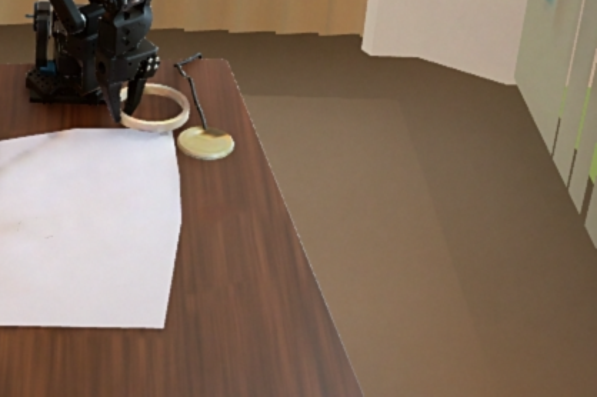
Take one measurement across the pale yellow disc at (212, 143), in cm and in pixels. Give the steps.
Actual size ≈ 6.6 cm
Edges: (177, 143), (233, 143)
Size in pixels = 233 − 177 = 56 px
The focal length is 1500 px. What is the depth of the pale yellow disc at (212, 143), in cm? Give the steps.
Depth = focal length × actual size ÷ size in pixels = 1500 × 6.6 ÷ 56 = 176.8 cm
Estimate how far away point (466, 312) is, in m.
2.719
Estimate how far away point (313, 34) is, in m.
3.631
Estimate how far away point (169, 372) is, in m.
1.398
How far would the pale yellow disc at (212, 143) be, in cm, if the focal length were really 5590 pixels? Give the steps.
Depth = focal length × actual size ÷ size in pixels = 5590 × 6.6 ÷ 56 = 658.8 cm
